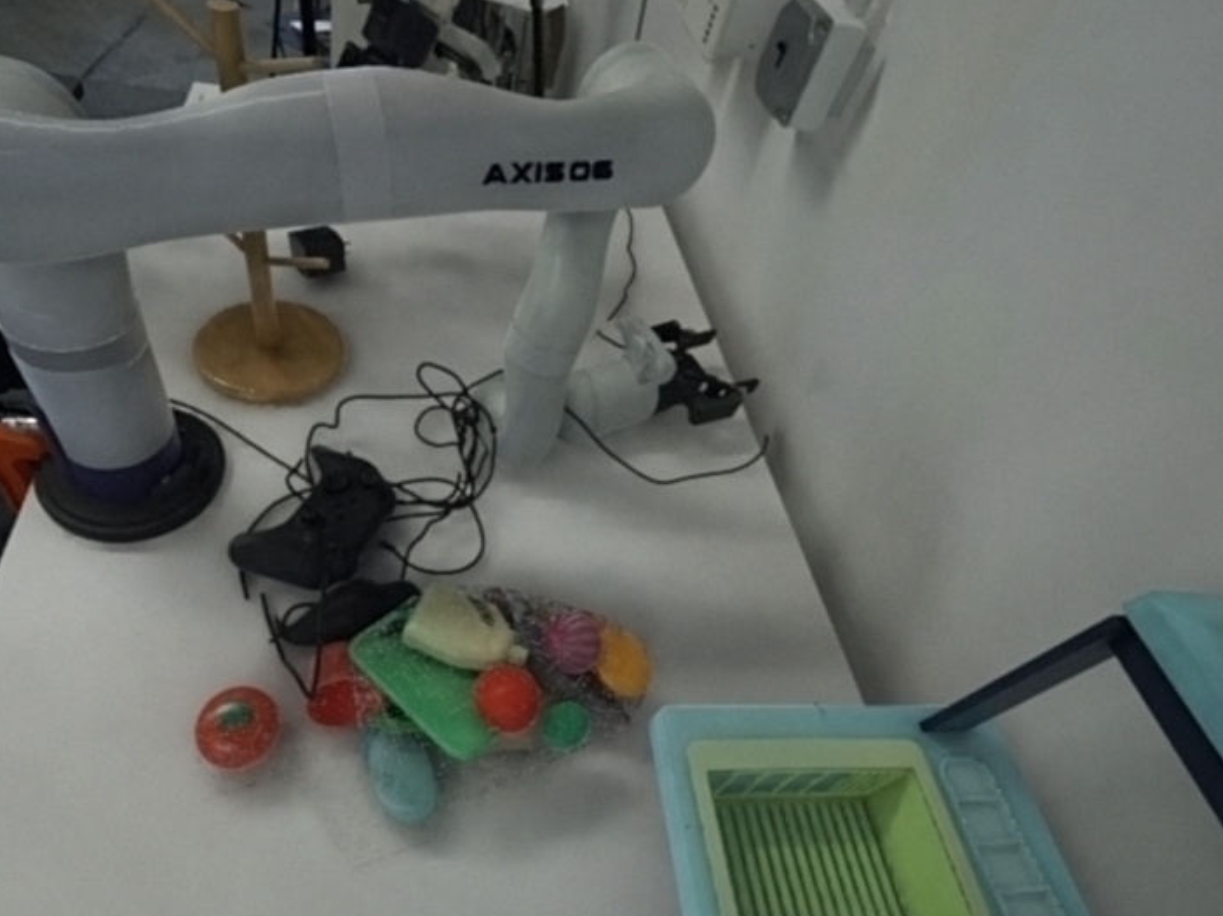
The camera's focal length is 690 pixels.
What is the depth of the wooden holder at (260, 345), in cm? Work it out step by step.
Actual size ≈ 14.4 cm
Opposite edges: (227, 308), (346, 345)
Apparent size = sqrt((346 - 227)^2 + (345 - 308)^2) = 125 px
Depth = focal length * actual size / apparent size = 690 * 14.4 / 125 = 79.5 cm
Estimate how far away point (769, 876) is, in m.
0.489
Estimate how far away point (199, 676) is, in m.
0.556
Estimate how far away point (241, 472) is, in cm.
68.2
